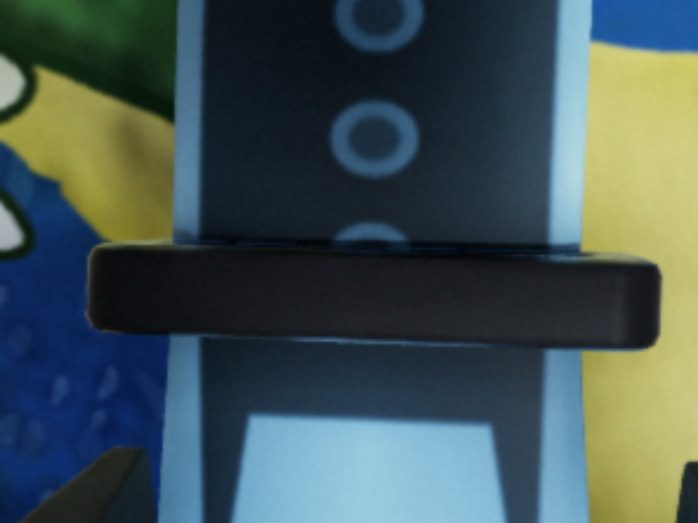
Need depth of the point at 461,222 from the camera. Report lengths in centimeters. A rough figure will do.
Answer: 7 centimeters
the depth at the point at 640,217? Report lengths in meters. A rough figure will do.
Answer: 0.15 meters
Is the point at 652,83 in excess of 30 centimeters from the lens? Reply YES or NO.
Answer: NO
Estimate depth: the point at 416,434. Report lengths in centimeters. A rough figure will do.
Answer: 7 centimeters
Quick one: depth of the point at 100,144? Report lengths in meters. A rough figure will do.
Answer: 0.14 meters
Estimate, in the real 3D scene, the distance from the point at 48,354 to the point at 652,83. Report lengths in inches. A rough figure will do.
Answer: 3 inches
